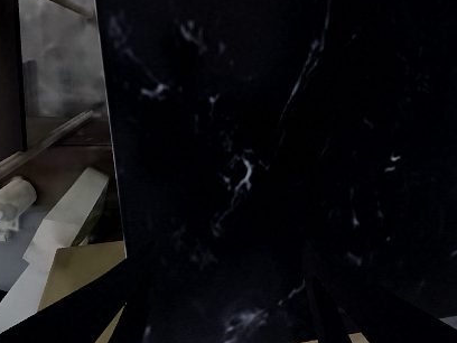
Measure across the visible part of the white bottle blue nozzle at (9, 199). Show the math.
Physical size ~ 7.3 cm
Edges: (0, 189), (21, 212)
Size in pixels = sqrt((21 - 0)**2 + (212 - 189)**2) = 31 px
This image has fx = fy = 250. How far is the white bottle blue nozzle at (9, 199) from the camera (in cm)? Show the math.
Distance = focal length * physical size / size in pixels = 250 * 7.3 / 31 = 58.9 cm
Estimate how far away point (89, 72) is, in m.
0.879
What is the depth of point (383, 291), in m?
0.066
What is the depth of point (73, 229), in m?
0.517
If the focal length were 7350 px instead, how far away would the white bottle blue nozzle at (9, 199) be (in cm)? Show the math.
Distance = focal length * physical size / size in pixels = 7350 * 7.3 / 31 = 1730.8 cm
